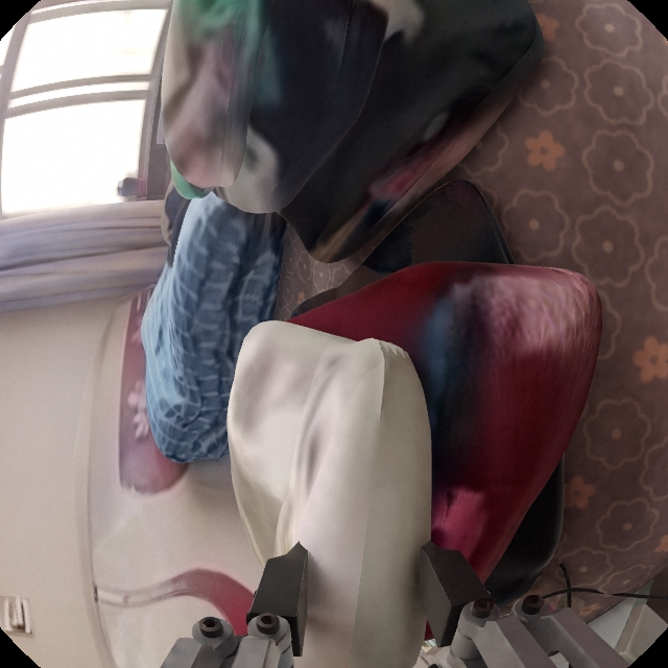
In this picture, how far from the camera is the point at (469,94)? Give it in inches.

4.9

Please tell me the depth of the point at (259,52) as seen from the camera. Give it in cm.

11.8

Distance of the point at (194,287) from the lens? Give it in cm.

42.1

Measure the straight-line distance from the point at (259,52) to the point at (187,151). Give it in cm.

7.4

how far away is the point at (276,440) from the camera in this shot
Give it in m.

0.189

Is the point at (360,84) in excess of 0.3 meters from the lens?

no

